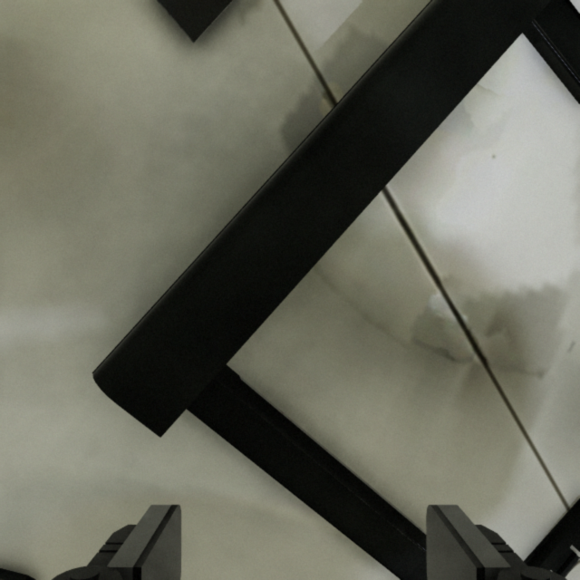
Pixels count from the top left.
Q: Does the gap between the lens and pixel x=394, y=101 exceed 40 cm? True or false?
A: False.
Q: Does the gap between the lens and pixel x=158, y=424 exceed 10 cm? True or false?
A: True.
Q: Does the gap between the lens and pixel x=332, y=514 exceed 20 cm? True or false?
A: True.
